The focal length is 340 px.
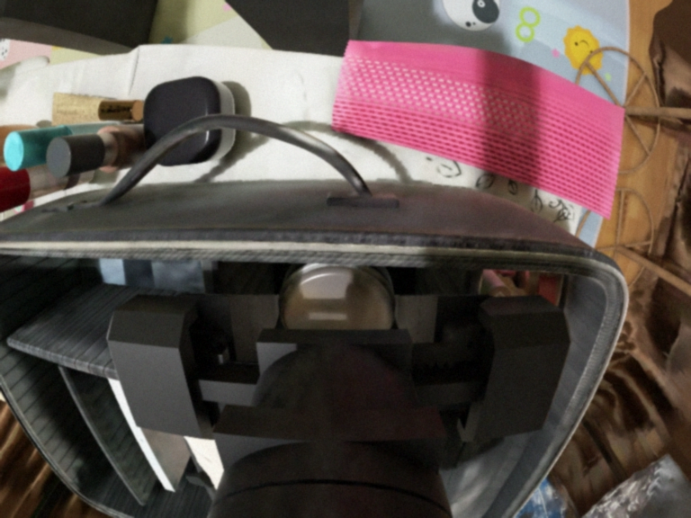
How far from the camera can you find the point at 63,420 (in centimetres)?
25.3

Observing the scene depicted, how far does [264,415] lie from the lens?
0.220 ft

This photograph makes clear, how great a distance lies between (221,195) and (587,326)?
23.5cm

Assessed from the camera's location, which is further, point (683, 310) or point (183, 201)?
point (683, 310)

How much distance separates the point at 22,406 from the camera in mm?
200

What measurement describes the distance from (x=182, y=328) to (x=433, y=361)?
0.303 ft

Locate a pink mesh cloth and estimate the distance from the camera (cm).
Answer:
(585, 137), 24.1 cm

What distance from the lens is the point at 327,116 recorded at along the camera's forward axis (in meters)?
0.259

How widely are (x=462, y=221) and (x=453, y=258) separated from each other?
31 millimetres

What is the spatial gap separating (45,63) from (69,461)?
1.475 ft

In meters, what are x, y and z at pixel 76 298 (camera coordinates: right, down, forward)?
(-0.277, 0.040, 0.272)

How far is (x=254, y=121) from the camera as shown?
0.528ft

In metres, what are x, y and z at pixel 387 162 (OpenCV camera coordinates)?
(0.035, -0.080, 0.272)

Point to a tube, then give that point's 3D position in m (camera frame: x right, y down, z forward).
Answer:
[71,113], at (-0.269, -0.143, 0.236)

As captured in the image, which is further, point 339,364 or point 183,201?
point 183,201

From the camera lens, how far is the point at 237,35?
0.565 meters

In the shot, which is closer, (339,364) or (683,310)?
(339,364)

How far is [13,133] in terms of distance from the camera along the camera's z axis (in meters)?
0.141

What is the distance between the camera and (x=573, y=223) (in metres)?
0.285
